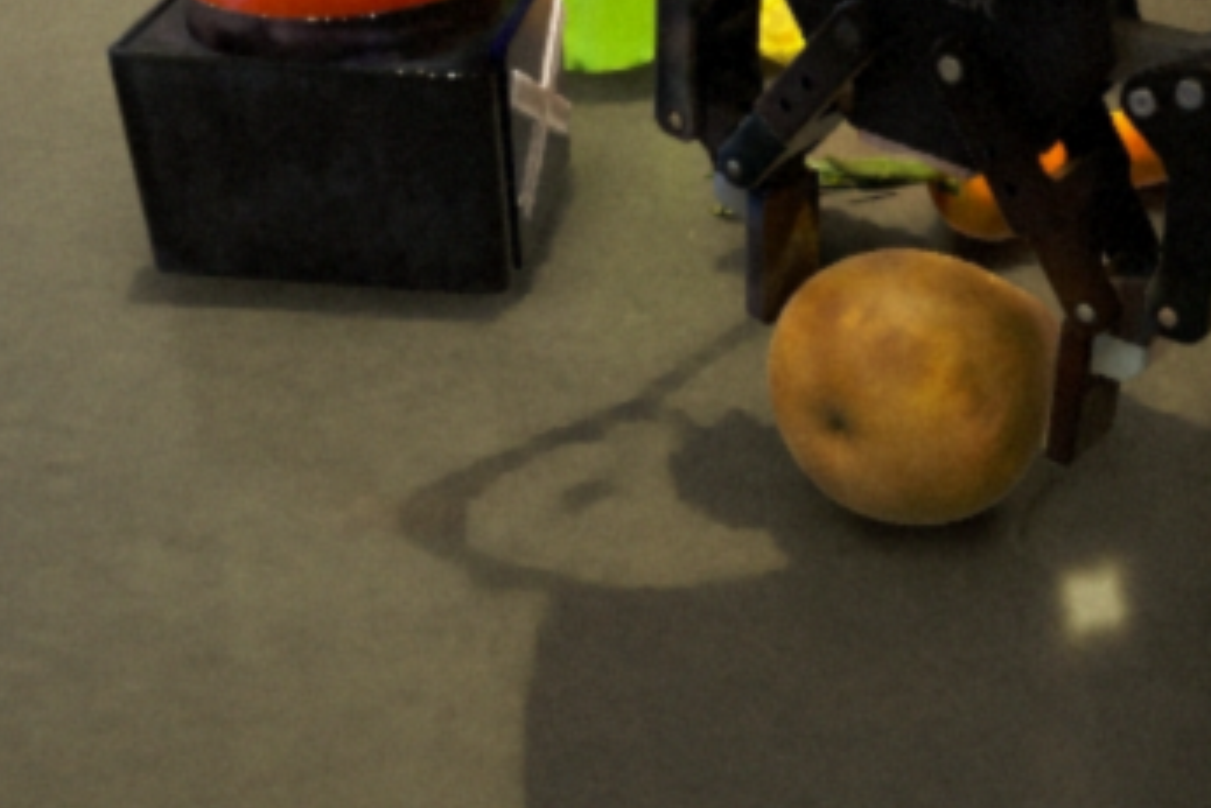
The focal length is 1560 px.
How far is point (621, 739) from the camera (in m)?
0.327
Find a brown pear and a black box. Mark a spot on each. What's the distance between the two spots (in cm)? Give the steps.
Brown pear: at (876, 393), depth ≈ 34.8 cm
Black box: at (428, 103), depth ≈ 42.9 cm
Difference in the image plane ≈ 14.4 cm
Depth difference = 42.9 - 34.8 = 8.1 cm
Straight-line distance = √(difference in the image plane² + depth difference²) = √(14.4² + 8.1²) = 16.5 cm
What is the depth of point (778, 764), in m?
0.324
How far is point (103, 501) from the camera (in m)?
0.381
